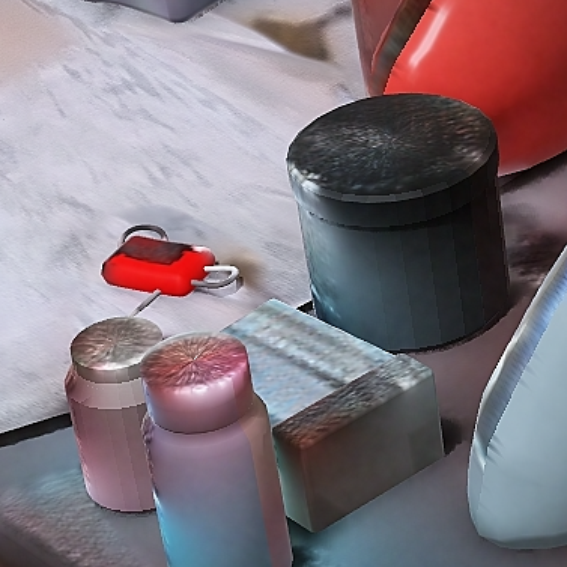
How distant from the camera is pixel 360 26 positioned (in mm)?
1735

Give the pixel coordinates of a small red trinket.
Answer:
(164, 275)

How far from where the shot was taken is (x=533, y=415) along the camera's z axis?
1.383 m

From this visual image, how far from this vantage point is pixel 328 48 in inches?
72.39

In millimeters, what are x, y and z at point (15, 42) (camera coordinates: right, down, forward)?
(-164, -148, 1900)

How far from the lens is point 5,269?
66.00 inches

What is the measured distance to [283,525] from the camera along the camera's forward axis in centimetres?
140.4

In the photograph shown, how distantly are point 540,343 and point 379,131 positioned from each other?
21.6 cm

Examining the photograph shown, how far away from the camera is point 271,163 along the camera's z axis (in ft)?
5.690

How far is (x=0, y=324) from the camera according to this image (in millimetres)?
1628

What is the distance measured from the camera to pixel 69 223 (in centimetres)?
170.9

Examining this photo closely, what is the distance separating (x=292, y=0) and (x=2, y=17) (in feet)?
0.605

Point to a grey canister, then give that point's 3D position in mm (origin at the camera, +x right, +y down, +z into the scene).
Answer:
(445, 285), at (81, 1, 1536)

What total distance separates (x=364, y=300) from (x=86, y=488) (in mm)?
171

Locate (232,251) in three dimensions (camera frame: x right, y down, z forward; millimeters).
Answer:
(-27, -17, 1657)

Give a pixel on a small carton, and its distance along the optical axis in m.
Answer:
(400, 442), 1.456 m

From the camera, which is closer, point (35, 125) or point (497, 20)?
point (497, 20)

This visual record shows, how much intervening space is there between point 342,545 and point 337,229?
17.5 centimetres

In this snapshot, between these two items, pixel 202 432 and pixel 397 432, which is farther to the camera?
pixel 397 432

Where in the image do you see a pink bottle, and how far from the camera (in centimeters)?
(242, 561), 139.1 centimeters

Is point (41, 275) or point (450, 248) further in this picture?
point (41, 275)
